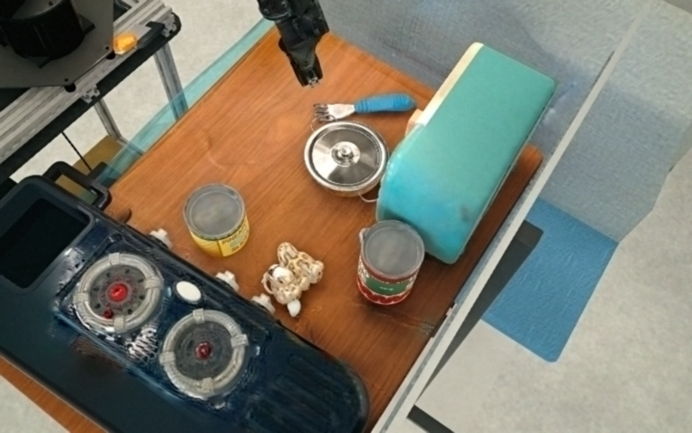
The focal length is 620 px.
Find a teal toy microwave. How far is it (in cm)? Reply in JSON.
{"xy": [492, 124], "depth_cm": 62.1}
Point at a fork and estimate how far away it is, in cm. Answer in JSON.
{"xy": [378, 102], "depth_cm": 79.9}
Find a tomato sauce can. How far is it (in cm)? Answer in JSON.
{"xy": [398, 244], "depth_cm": 64.6}
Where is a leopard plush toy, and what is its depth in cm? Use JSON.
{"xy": [297, 267], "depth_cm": 67.8}
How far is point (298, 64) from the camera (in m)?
0.604
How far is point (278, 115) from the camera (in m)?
0.804
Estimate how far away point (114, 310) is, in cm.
63.3
